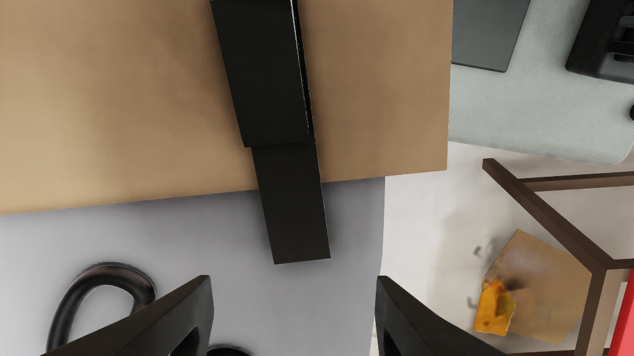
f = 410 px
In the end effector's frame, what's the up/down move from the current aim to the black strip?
5.0 cm up
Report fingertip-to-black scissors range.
approximately 13.9 cm
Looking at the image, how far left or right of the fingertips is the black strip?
1.0 cm to the left
